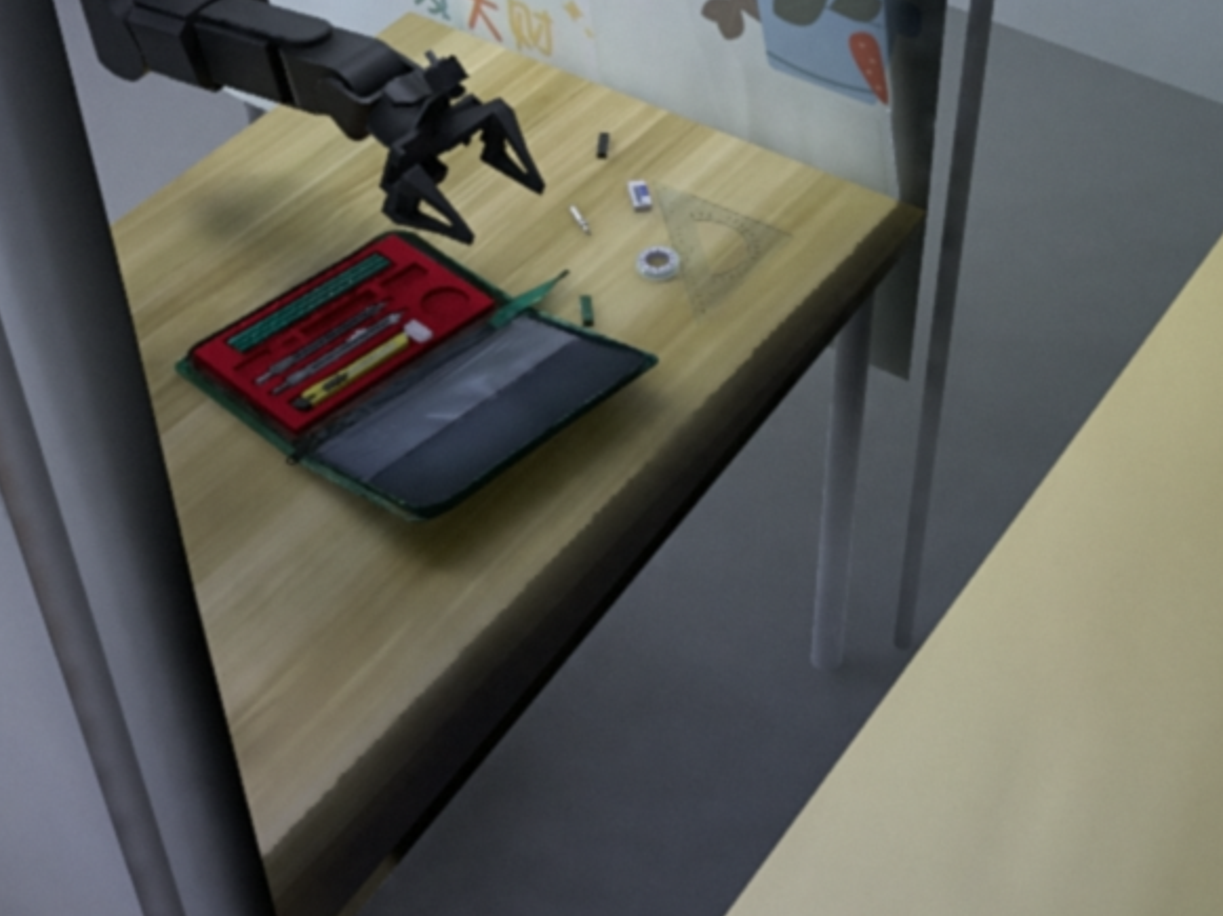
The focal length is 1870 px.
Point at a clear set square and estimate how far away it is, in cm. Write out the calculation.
Location: (697, 209)
Edges: (676, 251), (766, 223)
Size in pixels = √((766 - 676)² + (251 - 223)²) = 94 px
True size ≈ 10.3 cm
Depth = focal length · true size / size in pixels = 1870 · 10.3 / 94 = 204.9 cm
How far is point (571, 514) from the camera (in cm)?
164.2
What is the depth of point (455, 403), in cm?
170.6
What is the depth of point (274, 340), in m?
1.776
